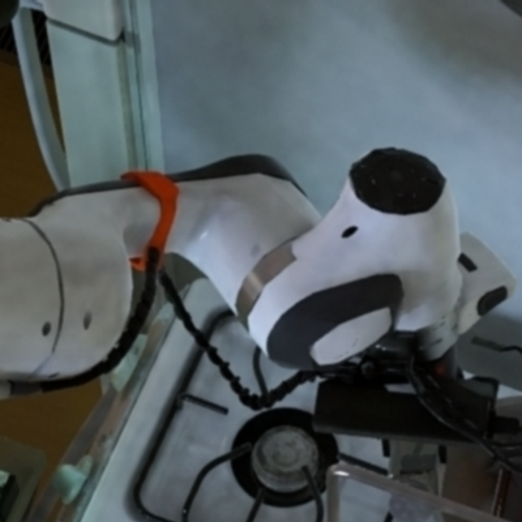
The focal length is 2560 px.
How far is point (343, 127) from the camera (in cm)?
225.4
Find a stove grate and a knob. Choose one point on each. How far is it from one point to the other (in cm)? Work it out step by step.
Stove grate: pixel (206, 469), depth ≈ 233.2 cm
Knob: pixel (68, 480), depth ≈ 240.7 cm
Difference in the image plane ≈ 13.5 cm
Depth difference = 240.7 - 233.2 = 7.5 cm
Distance = √(difference in the image plane² + depth difference²) = √(13.5² + 7.5²) = 15.4 cm
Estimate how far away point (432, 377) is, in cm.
196.8
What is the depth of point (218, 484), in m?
2.383
